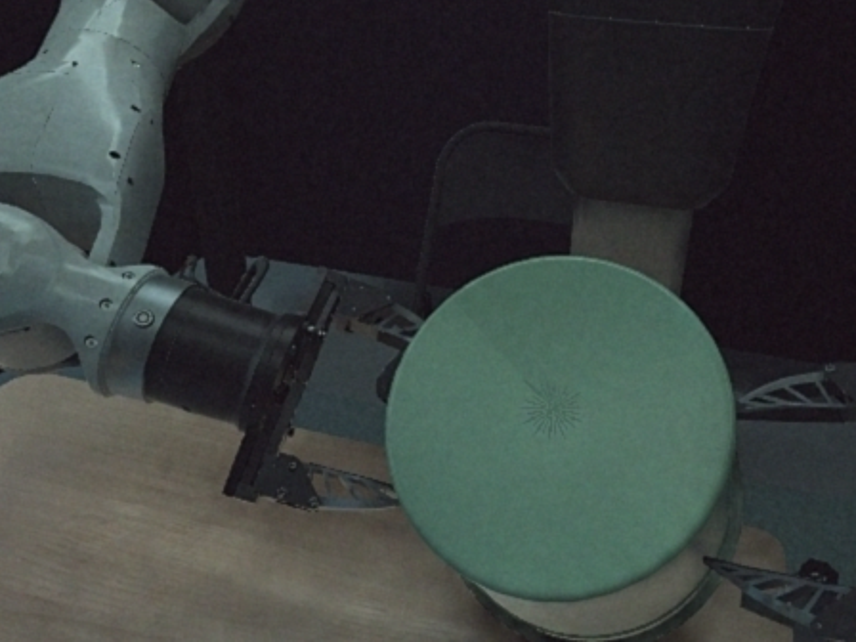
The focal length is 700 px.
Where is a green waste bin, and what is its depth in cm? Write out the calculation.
Location: (568, 522)
Endpoints: (386, 449), (735, 449)
Span in the image = 735 − 386 = 349 px
Real span ≈ 16.1 cm
Distance = focal length × real span ÷ span in the image = 700 × 16.1 ÷ 349 = 32.3 cm
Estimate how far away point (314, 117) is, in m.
1.883
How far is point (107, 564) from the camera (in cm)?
53.3
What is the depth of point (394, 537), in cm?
57.4
